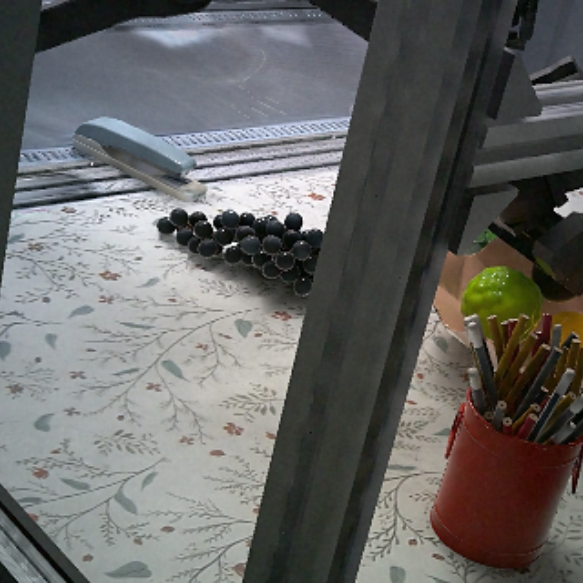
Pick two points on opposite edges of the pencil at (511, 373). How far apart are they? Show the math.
Actual size ≈ 5.7 cm
Opposite edges: (499, 396), (535, 333)
Size in the image = √((535 − 499)² + (396 − 333)²) = 73 px
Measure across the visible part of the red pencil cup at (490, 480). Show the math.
Actual size ≈ 8.9 cm
Opposite edges: (446, 466), (559, 503)
Size in the image = √((559 − 446)² + (503 − 466)²) = 119 px
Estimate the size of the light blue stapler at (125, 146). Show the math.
Actual size ≈ 15.6 cm
Opposite edges: (80, 124), (207, 188)
Size in the image = √((207 − 80)² + (188 − 124)²) = 142 px
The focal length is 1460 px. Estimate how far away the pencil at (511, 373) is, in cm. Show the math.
Distance from the camera = focal length × actual size ÷ size in the image = 1460 × 5.7 ÷ 73 = 114.0 cm
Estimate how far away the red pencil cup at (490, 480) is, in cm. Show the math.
Distance from the camera = focal length × actual size ÷ size in the image = 1460 × 8.9 ÷ 119 = 109.2 cm
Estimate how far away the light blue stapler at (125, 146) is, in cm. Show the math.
Distance from the camera = focal length × actual size ÷ size in the image = 1460 × 15.6 ÷ 142 = 160.4 cm
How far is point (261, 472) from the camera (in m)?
1.143
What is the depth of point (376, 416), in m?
0.668
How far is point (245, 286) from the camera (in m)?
1.407
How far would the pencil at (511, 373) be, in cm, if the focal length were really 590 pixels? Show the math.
Distance from the camera = focal length × actual size ÷ size in the image = 590 × 5.7 ÷ 73 = 46.1 cm
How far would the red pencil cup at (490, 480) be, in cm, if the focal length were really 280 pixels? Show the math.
Distance from the camera = focal length × actual size ÷ size in the image = 280 × 8.9 ÷ 119 = 20.9 cm
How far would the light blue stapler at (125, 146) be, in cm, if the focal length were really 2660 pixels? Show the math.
Distance from the camera = focal length × actual size ÷ size in the image = 2660 × 15.6 ÷ 142 = 292.2 cm
